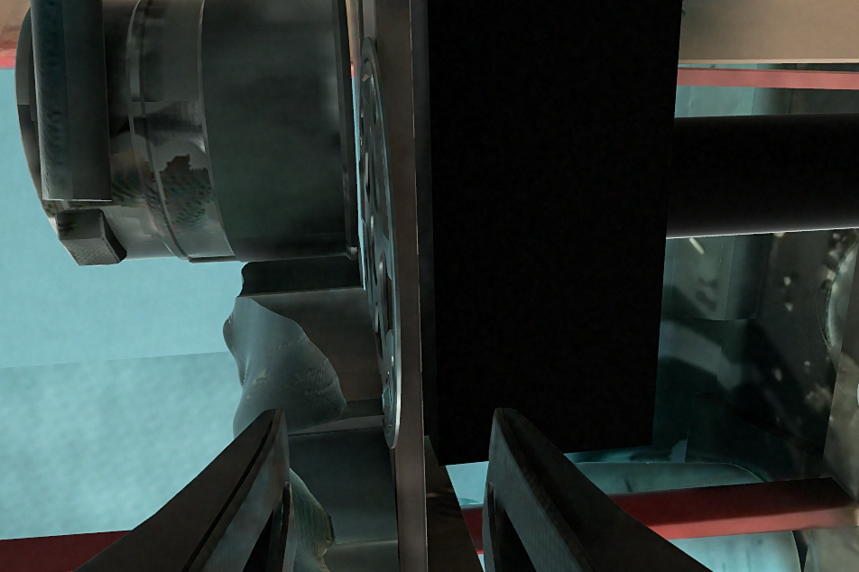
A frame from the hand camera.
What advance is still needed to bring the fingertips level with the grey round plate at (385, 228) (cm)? about 2.4 centimetres
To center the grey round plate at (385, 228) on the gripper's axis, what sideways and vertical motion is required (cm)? right by 0.1 centimetres, then up by 2.9 centimetres
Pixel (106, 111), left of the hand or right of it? left
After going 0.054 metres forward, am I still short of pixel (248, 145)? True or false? true
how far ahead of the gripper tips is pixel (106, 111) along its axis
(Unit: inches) about 4.8 inches
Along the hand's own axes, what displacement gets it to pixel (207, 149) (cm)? left by 6.0 centimetres, then up by 1.5 centimetres, then forward by 12.6 centimetres
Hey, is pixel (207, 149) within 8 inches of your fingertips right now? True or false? true
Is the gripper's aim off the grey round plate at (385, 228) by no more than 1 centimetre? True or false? false
